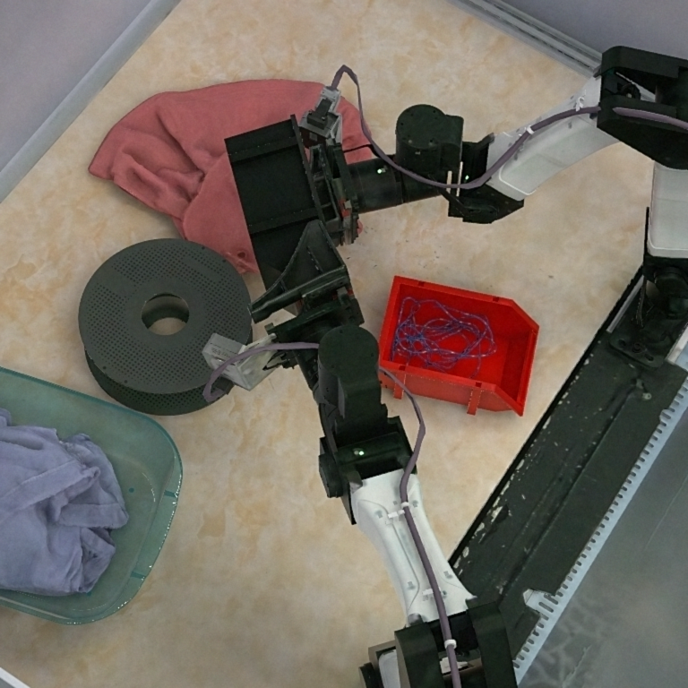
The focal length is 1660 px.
I'd like the distance from the camera to the spot at (x=321, y=83). I need it in m. Round it. Just the number.
Answer:
2.1
I want to know how far the spot at (x=430, y=28) is from the camera. I need it in m. Round it. Just the number.
Answer:
2.2
Quick one: depth of the spot at (x=121, y=12), in m? Round it. Just the number.
Answer:
2.2
So how far away from us is the spot at (x=508, y=436) in this picture, in m? Round it. Just the number.
Answer:
1.9
Are the camera and the spot at (x=180, y=442) separated by more than 1 metre? Reply YES or NO.
Answer:
YES.
Does the spot at (x=302, y=254) appear deeper in the image than the spot at (x=247, y=262)? Reply YES or NO.
Answer:
NO.
